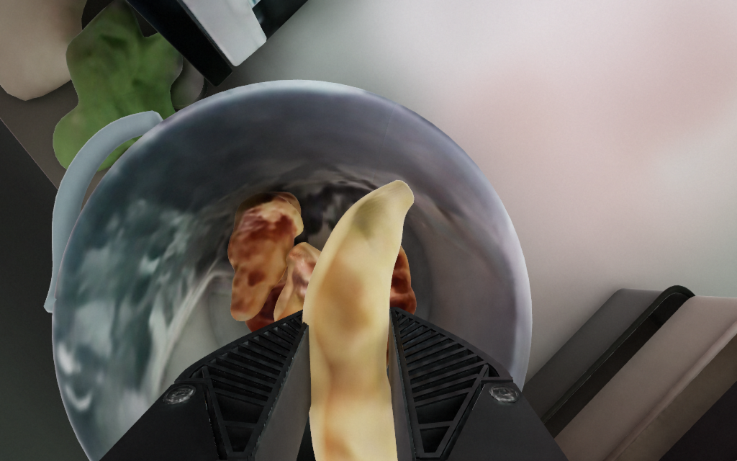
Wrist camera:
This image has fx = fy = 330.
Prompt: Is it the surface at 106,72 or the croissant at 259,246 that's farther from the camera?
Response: The surface at 106,72

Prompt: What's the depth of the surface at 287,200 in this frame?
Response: 244 millimeters

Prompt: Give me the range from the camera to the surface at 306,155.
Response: 219 millimeters

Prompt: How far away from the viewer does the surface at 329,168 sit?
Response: 238 millimeters

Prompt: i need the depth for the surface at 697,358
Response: 250 millimeters

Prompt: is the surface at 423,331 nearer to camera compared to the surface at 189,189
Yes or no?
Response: Yes

